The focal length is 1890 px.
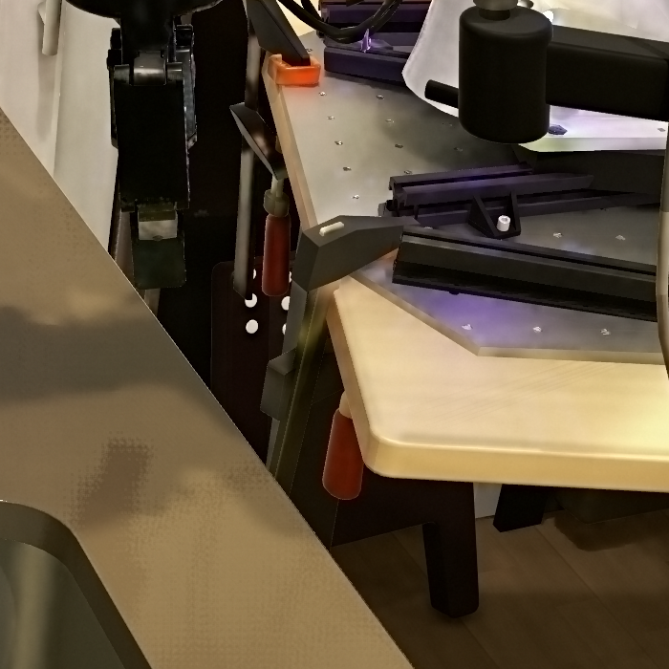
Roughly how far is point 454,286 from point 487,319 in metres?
0.03

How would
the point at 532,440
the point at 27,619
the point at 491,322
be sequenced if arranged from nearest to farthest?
the point at 27,619, the point at 532,440, the point at 491,322

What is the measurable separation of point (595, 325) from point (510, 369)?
0.07m

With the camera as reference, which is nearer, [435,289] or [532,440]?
[532,440]

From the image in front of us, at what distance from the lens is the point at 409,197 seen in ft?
3.79

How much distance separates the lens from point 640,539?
8.029ft

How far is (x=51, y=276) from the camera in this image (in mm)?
956

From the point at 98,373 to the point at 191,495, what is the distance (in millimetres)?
102

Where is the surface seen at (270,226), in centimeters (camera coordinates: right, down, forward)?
(-4.8, -8.1, 141.3)

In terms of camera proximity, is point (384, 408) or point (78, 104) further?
point (78, 104)

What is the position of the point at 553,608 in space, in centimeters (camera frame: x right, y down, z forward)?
(26.6, 33.3, 229.3)

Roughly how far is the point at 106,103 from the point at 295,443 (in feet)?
2.55

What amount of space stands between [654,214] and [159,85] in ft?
1.88

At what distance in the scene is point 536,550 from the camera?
239.1 cm

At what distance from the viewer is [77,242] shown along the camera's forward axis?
99.1 centimetres

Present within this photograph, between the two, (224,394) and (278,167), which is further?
(224,394)

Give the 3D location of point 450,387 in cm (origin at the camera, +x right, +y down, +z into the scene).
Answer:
(6.4, 2.9, 103.9)

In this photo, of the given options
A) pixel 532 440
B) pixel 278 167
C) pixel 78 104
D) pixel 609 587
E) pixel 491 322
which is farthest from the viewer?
pixel 609 587

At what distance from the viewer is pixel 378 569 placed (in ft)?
7.57

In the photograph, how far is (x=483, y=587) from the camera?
230.7 centimetres

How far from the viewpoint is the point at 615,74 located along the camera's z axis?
673 millimetres

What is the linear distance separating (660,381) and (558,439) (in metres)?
0.10

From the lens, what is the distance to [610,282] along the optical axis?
1.10 m
